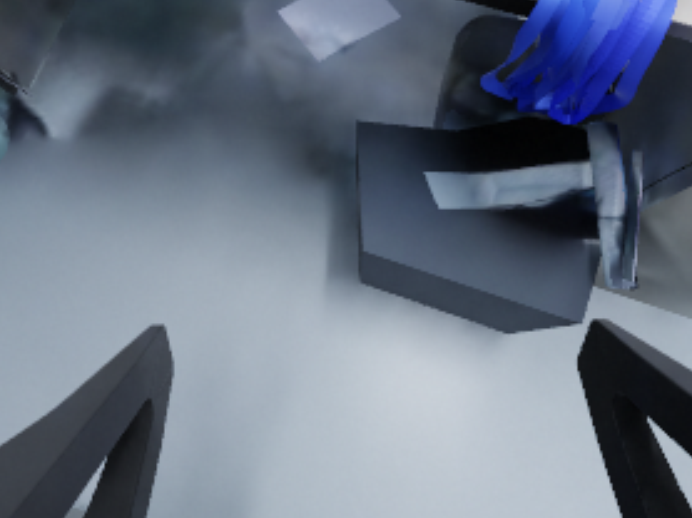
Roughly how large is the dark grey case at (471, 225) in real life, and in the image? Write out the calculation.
True span ≈ 34.8 cm
Endpoints: (359, 225), (639, 225)
Span in pixels = 639 - 359 = 280 px
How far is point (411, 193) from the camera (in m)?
0.772
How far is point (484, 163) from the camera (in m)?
0.776
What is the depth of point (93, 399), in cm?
8.6
